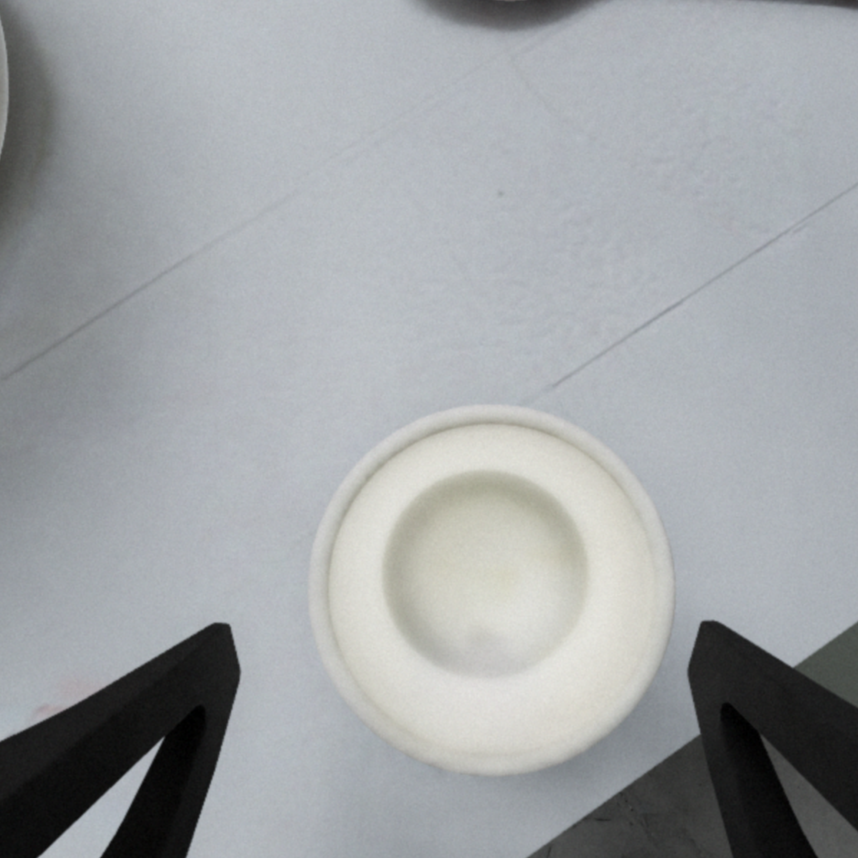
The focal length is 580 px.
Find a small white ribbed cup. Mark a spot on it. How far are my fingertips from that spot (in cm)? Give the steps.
Where the fingertips would meet: at (464, 648), depth ≈ 11.3 cm
Small white ribbed cup: at (456, 535), depth ≈ 16.3 cm
Forward = object depth - fingertip depth = 16.3 - 11.3 = 5.0 cm
Right of the fingertips ≈ -0.3 cm
Down from the fingertips ≈ -1.8 cm
Total distance = sqrt(forward^2 + right^2 + down^2) = sqrt(5.0^2 + (-0.3)^2 + (-1.8)^2) = 5.3 cm
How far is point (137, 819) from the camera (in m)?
0.091
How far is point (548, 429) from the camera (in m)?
0.103
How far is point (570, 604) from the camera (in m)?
0.159
